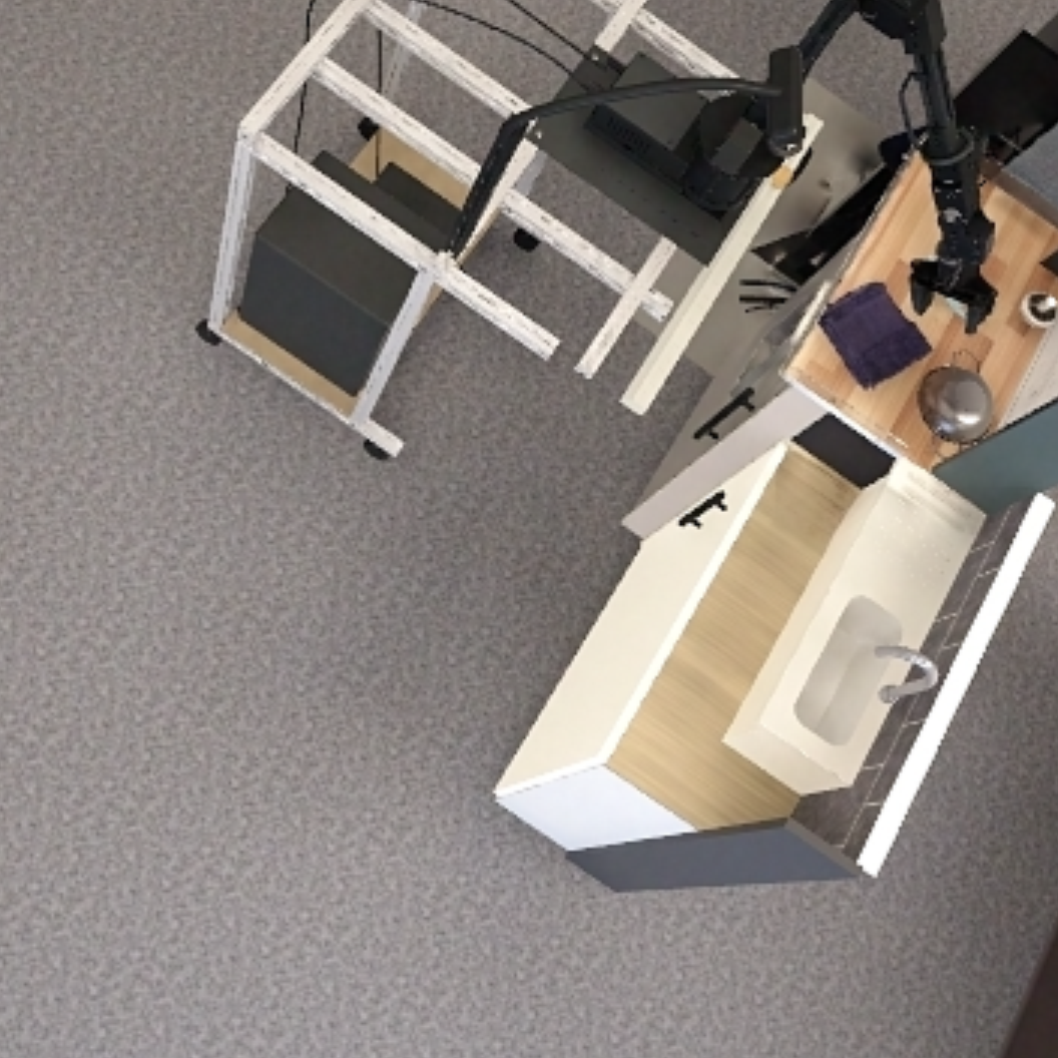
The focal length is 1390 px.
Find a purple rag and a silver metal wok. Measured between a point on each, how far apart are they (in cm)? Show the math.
Purple rag: at (873, 344), depth ≈ 161.2 cm
Silver metal wok: at (951, 401), depth ≈ 159.4 cm
Offset across the image ≈ 10.8 cm
Depth offset = 161.2 - 159.4 = 1.8 cm
Distance = √(offset across the image² + depth offset²) = √(10.8² + 1.8²) = 10.9 cm
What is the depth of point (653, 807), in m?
1.572
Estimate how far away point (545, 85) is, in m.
2.327
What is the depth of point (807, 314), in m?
1.752
